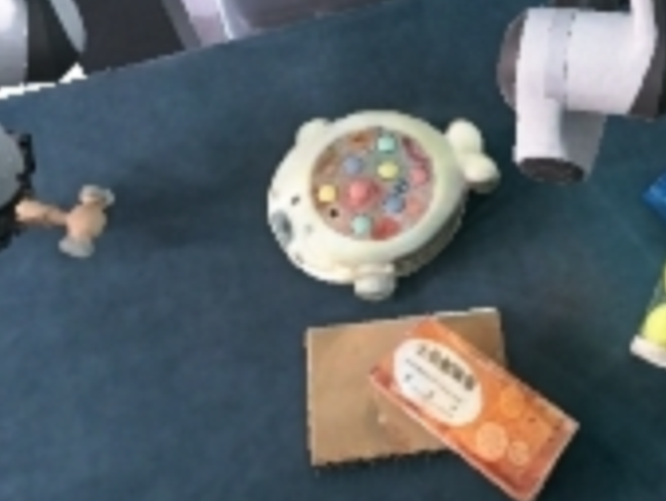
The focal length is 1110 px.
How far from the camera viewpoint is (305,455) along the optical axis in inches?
47.60

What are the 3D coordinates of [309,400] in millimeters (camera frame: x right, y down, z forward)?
(-20, 156, 1218)

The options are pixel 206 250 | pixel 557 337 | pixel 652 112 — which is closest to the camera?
pixel 652 112

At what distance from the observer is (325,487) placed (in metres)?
1.195

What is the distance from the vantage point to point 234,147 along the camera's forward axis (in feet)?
4.399

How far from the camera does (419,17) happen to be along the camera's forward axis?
4.504ft

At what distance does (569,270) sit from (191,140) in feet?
1.537

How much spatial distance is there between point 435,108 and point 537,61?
0.333 m

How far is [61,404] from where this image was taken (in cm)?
126.2

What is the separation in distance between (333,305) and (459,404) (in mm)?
195

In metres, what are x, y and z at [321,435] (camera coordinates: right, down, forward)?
(-0.008, 0.191, 1.204)

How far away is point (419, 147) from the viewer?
125.8cm

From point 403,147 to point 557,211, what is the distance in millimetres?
192

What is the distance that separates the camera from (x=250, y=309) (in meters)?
1.271

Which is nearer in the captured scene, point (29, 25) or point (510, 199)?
point (29, 25)

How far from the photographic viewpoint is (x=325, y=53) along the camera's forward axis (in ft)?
4.497

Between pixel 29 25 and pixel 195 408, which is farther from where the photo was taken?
pixel 195 408
